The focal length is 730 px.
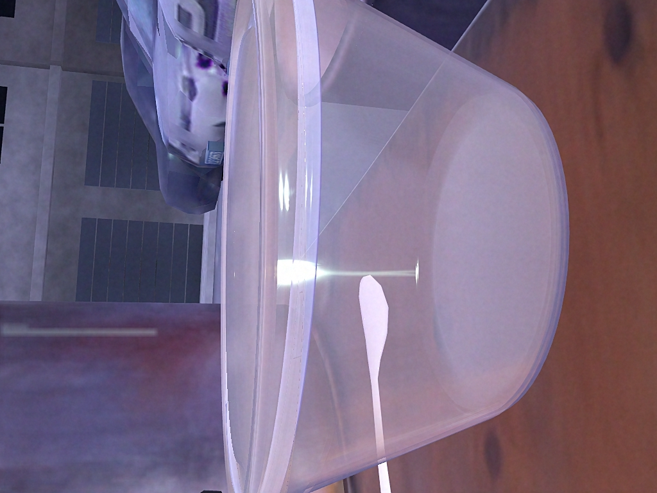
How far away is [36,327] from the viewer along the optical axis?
371 millimetres

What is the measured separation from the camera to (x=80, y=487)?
0.30 metres

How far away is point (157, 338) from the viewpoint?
37.3cm

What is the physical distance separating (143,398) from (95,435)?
0.03 metres

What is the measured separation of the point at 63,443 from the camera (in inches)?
12.28

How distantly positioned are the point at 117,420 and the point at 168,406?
2.3 centimetres

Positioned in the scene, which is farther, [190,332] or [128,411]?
[190,332]

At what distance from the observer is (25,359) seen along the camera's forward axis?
0.34m

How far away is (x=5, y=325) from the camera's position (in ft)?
1.21

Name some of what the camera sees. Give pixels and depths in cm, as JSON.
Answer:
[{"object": "clear plastic bowl", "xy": [398, 268], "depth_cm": 13.6}, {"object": "clear plastic lid", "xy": [274, 295], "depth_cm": 12.2}]

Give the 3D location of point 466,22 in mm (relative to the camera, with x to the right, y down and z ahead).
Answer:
(63, -103, 337)

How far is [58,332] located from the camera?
1.208ft

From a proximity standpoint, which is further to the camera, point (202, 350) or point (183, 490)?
point (202, 350)

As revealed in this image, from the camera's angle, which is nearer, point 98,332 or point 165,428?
point 165,428

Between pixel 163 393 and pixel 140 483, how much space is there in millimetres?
45

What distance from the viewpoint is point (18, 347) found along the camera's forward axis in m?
0.35

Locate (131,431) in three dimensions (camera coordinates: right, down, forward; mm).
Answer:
(-87, 81, 321)
